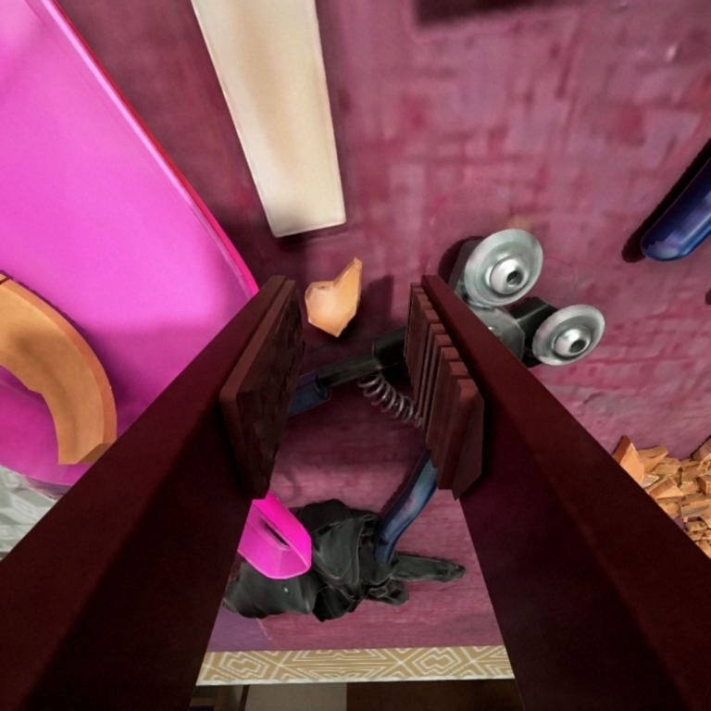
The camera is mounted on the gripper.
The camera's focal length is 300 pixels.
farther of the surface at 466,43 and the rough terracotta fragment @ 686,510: The rough terracotta fragment @ 686,510.
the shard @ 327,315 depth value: 10.5 cm.
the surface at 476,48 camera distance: 7.4 cm.
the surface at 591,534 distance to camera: 2.1 cm.
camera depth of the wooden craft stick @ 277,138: 8.0 cm.
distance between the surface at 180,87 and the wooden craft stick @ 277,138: 2.7 cm.
